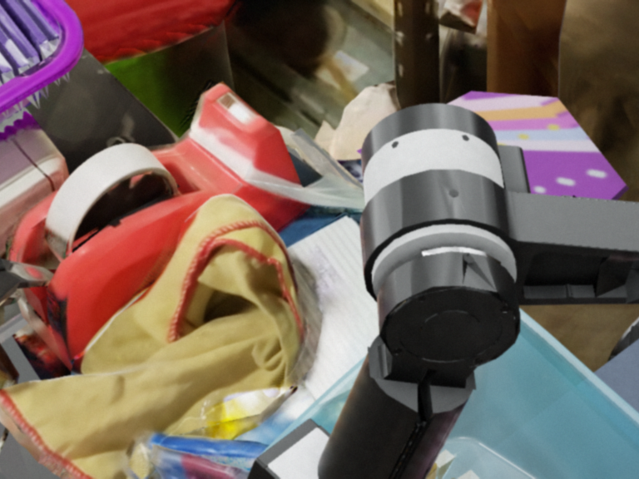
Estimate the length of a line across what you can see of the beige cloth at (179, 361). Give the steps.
Actual span ≈ 20.4 cm
Endpoints: (55, 474), (291, 260)
Span in the image = sqrt((291 - 55)^2 + (474 - 260)^2) = 319 px
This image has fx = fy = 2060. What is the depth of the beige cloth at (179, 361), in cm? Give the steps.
Depth = focal length * actual span / span in the image = 2060 * 20.4 / 319 = 131.7 cm
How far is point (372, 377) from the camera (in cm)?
85.8
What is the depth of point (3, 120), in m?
1.38
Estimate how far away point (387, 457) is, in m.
0.88
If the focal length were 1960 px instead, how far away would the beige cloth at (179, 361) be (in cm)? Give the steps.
Depth = focal length * actual span / span in the image = 1960 * 20.4 / 319 = 125.3 cm
